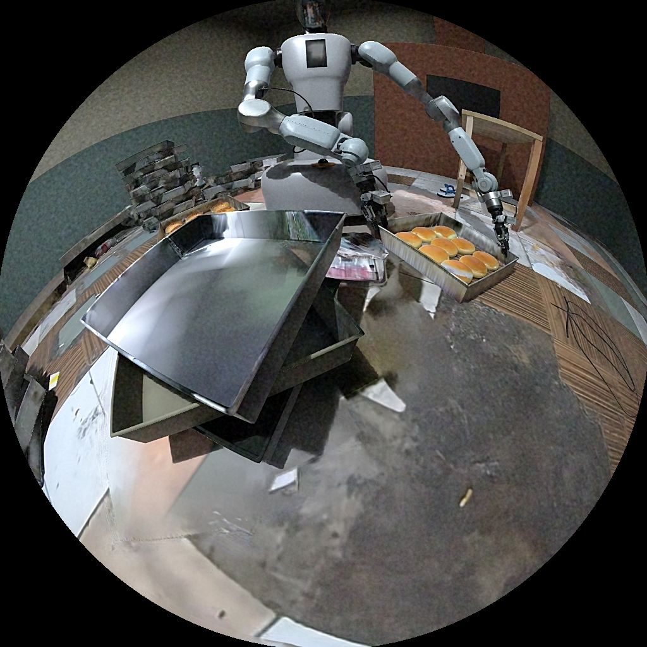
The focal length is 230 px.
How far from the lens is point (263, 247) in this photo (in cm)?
46.2

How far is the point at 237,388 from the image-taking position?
9.50 inches

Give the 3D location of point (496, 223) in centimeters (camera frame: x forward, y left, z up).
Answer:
(60.7, -64.7, 37.4)

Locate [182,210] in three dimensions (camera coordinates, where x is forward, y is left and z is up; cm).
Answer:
(120.6, 97.5, 78.3)

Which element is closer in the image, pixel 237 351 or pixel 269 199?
pixel 237 351

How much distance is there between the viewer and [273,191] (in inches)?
29.47

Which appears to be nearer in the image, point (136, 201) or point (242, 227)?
point (242, 227)

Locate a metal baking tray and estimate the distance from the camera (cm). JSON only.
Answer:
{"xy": [232, 335], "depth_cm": 29.5}

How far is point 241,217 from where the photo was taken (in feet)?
1.54

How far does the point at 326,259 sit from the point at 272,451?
1.046ft

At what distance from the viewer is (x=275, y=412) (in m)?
0.37

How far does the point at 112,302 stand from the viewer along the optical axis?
312 mm

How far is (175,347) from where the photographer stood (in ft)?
0.93

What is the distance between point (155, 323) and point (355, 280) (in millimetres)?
490

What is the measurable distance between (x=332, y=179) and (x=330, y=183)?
1.8 cm

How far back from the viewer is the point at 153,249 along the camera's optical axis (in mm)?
392

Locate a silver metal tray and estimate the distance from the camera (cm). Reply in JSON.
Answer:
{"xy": [431, 268], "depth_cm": 57.7}

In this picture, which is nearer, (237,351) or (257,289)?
(237,351)

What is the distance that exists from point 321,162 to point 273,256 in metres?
0.53
